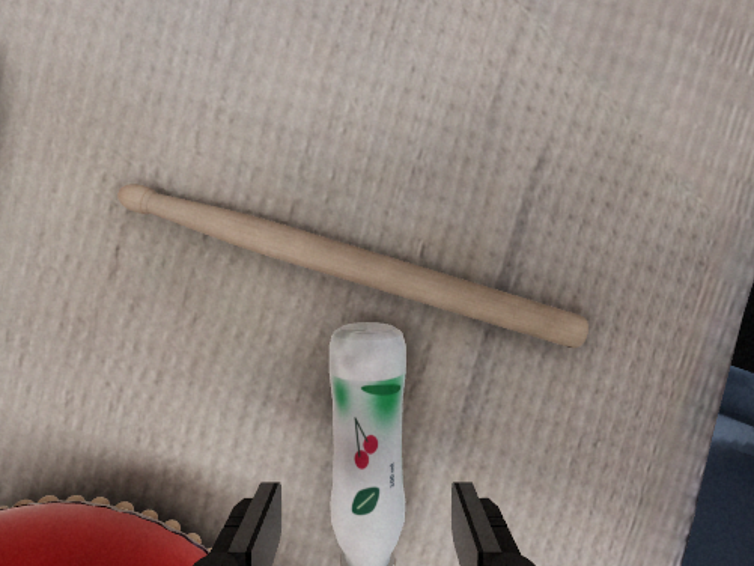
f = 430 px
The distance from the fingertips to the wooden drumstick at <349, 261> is 10 centimeters.
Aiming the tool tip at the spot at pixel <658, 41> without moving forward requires 14 centimeters to the right and 19 centimeters up.
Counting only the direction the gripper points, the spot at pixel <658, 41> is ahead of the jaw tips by 7 centimeters.
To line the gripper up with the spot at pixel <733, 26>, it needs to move 18 centimeters to the right.
